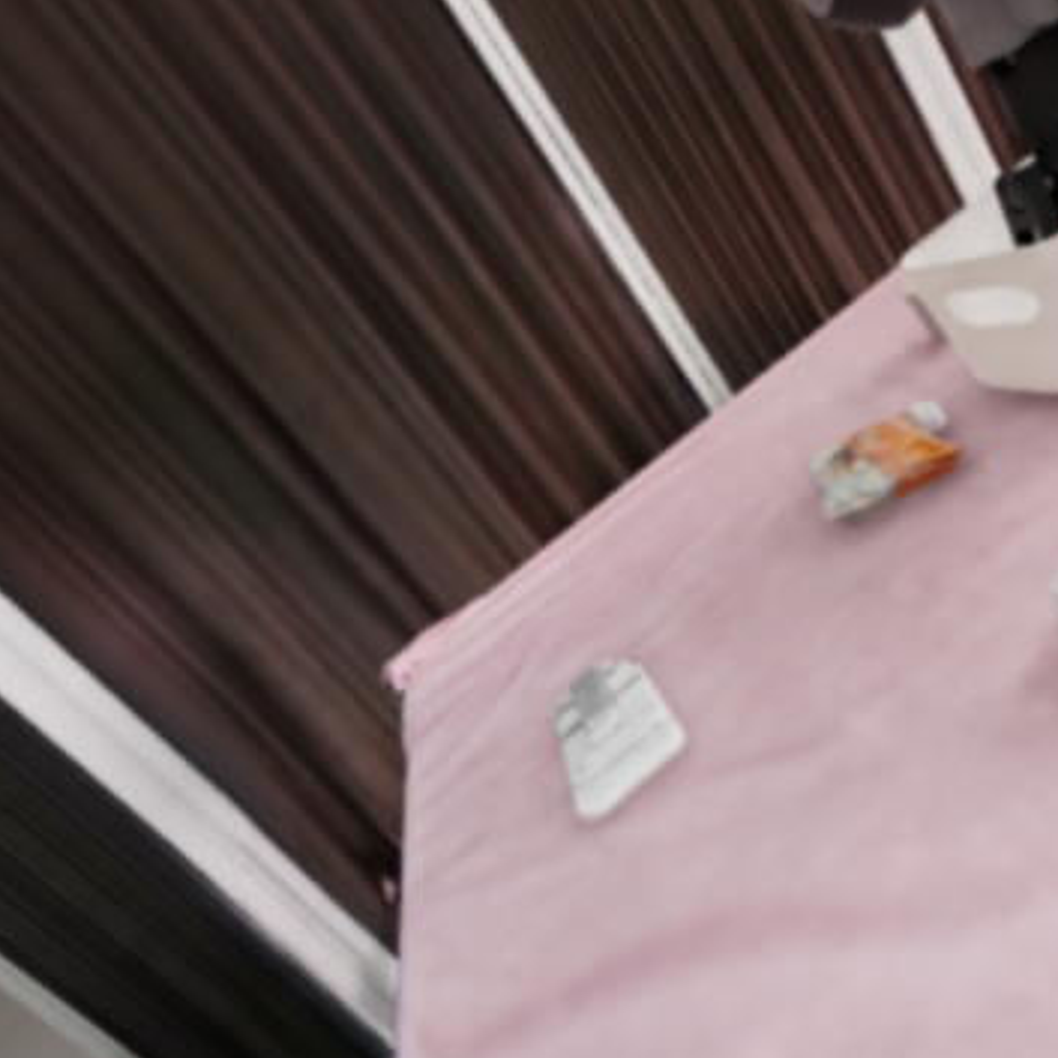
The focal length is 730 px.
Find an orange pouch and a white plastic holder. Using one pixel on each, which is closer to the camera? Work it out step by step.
Orange pouch: at (912, 463), depth: about 45.0 cm
White plastic holder: at (621, 729), depth: about 40.8 cm
Comparison: 40.8 < 45.0
Answer: white plastic holder
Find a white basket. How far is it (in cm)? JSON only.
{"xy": [999, 304], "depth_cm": 51.9}
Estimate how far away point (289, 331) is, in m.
0.804
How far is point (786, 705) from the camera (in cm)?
37.0
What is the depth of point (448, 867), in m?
0.433
